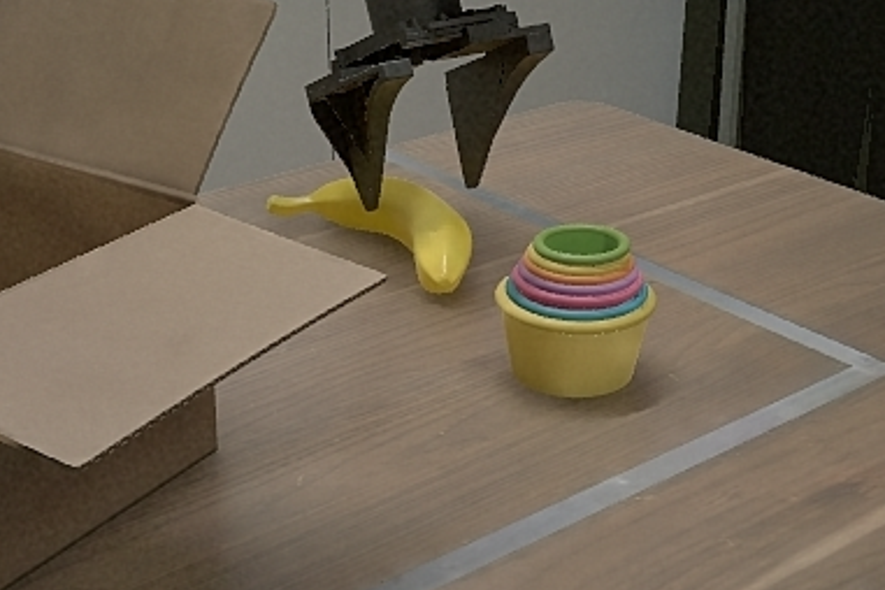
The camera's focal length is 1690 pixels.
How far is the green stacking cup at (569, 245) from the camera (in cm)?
88.8
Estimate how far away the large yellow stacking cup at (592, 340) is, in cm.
89.5
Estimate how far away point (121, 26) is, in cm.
81.9
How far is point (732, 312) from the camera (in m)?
0.998
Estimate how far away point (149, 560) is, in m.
0.747
